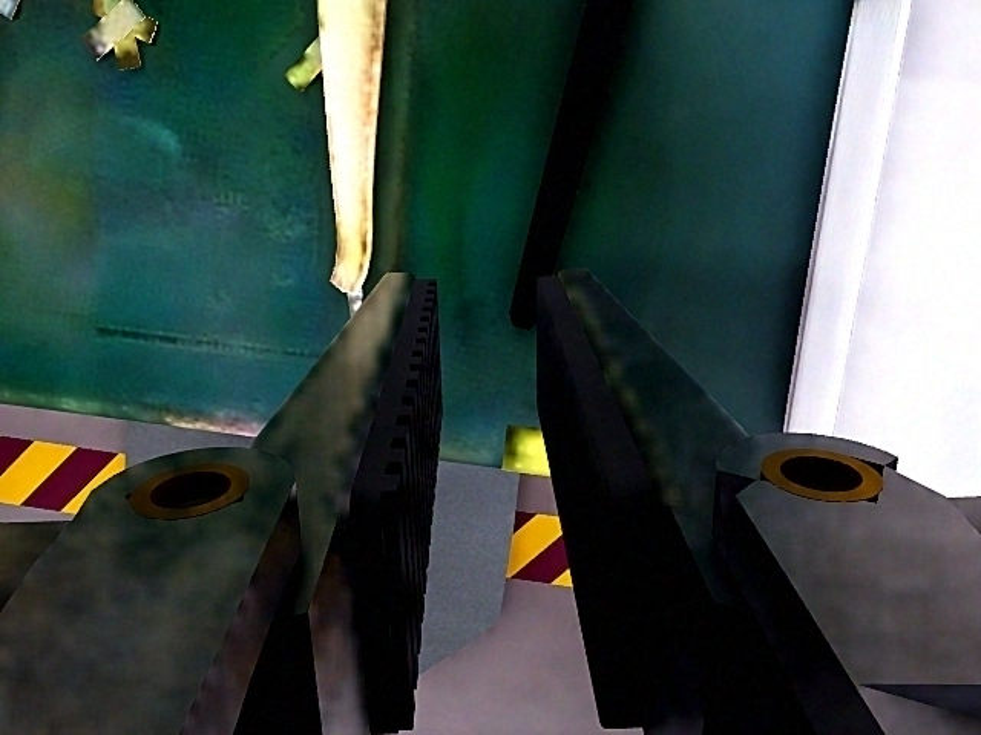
Could you work out how far sideways the hand must move to line up with the black tweezers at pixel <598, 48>?
Options: 0.026 m left | 0.026 m right
=> 0.026 m right
up or down, end-effector frame, gripper line to the black tweezers, how far
Options: 0.043 m up | 0.043 m down
=> 0.043 m up
Are the gripper and the spot at pixel <595, 48> aligned to within 0.03 m?
Options: No | Yes
=> No
the spot at pixel <958, 35> relative to the jaws, all three axes please
Options: 0.104 m left, 0.046 m down and 0.079 m forward | 0.104 m right, 0.046 m up and 0.079 m forward | 0.104 m right, 0.046 m down and 0.079 m forward | 0.104 m left, 0.046 m up and 0.079 m forward
=> 0.104 m right, 0.046 m up and 0.079 m forward
how far left right up down to get on the spot at pixel <360, 137>
Options: 0.028 m right and 0.024 m down | 0.028 m left and 0.024 m up | 0.028 m right and 0.024 m up | 0.028 m left and 0.024 m down
=> 0.028 m left and 0.024 m up
Along the gripper's forward direction, how far do the fingertips have left to the black tweezers?
Options: 0.084 m | 0.041 m
=> 0.084 m
